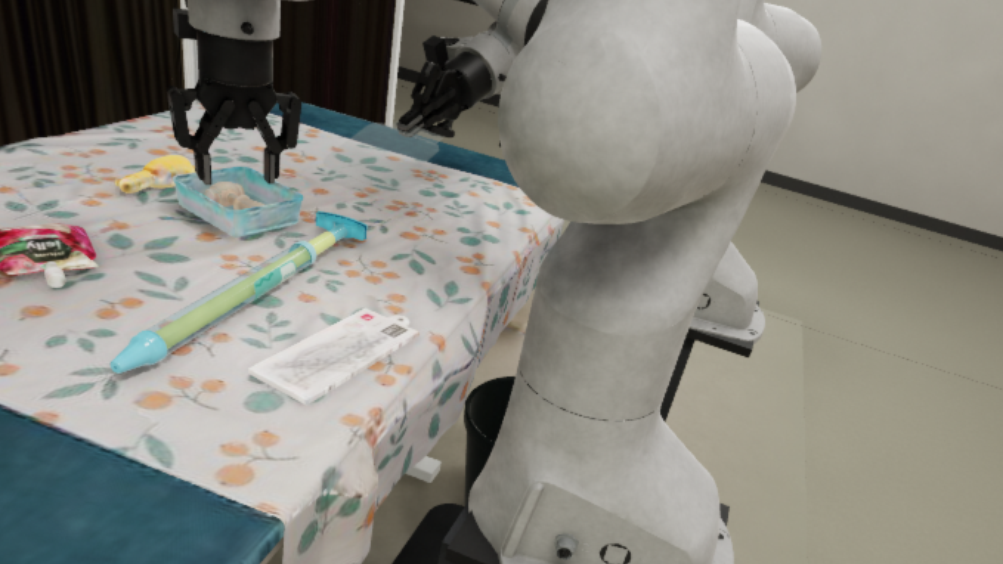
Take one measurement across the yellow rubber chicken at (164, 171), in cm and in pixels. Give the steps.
Physical size ≈ 11.0 cm
Opposite edges: (119, 187), (191, 163)
Apparent size = sqrt((191 - 119)^2 + (187 - 163)^2) = 76 px
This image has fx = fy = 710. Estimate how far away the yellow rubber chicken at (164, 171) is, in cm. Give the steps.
Distance from the camera = focal length * physical size / apparent size = 710 * 11.0 / 76 = 102.8 cm
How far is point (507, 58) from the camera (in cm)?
113.0
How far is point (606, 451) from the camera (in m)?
0.491
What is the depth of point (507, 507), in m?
0.525
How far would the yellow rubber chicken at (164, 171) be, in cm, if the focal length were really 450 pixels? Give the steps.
Distance from the camera = focal length * physical size / apparent size = 450 * 11.0 / 76 = 65.1 cm
